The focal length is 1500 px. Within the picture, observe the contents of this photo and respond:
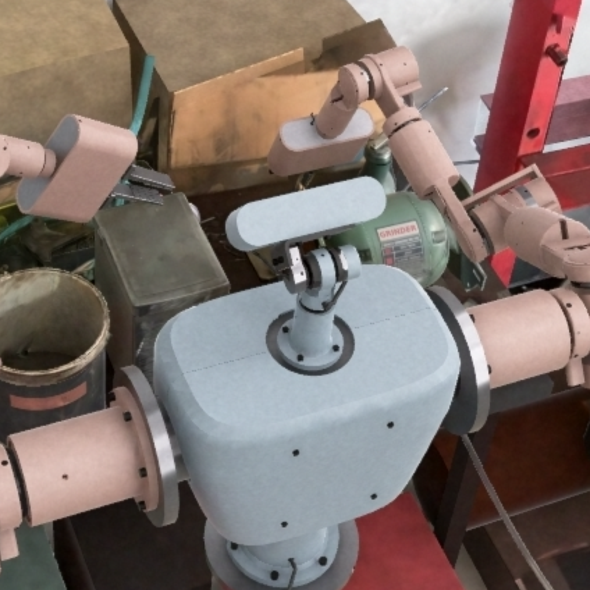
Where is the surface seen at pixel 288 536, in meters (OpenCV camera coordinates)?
(-0.007, 0.257, 1.624)

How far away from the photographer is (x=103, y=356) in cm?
210.1

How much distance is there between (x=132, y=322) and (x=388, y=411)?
637 millimetres

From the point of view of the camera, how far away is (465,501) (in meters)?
2.70

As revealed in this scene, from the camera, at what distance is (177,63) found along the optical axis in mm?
2380

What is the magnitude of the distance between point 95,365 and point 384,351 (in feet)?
2.11

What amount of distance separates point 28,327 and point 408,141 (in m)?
0.62

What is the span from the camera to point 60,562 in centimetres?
276.2

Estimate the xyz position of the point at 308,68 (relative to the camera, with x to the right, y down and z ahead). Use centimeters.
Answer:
(2.1, -36.4, 239.8)

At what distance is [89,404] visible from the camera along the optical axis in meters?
2.11

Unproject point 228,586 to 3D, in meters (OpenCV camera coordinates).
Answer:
(-0.076, 0.336, 1.759)

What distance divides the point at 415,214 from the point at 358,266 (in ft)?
2.63

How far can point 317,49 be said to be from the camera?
243.4 cm

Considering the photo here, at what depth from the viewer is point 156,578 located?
247.4cm

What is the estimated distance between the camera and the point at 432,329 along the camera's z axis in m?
1.56

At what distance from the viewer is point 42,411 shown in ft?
6.77
